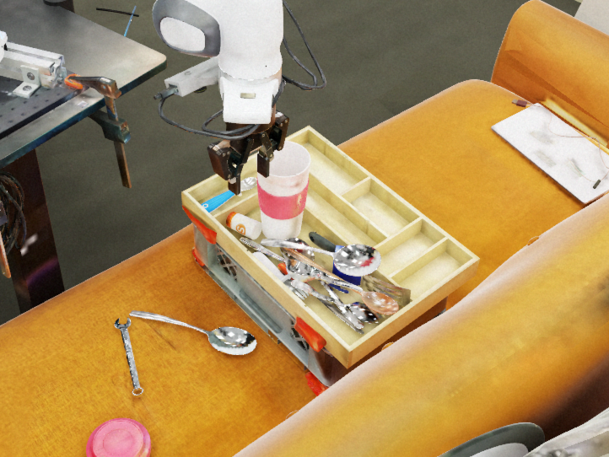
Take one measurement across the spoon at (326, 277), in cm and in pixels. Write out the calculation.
Actual size ~ 13.0 cm
Edge pixels: (285, 267), (360, 287)
Size in pixels = sqrt((360 - 285)**2 + (287 - 267)**2) = 78 px
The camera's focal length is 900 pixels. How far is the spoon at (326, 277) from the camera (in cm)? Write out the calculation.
Depth = focal length * actual size / size in pixels = 900 * 13.0 / 78 = 150.0 cm
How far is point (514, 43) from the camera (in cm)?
221.0
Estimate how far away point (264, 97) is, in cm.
122.0
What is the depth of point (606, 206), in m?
1.34
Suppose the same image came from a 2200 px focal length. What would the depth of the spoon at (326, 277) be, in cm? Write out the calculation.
Depth = focal length * actual size / size in pixels = 2200 * 13.0 / 78 = 366.7 cm
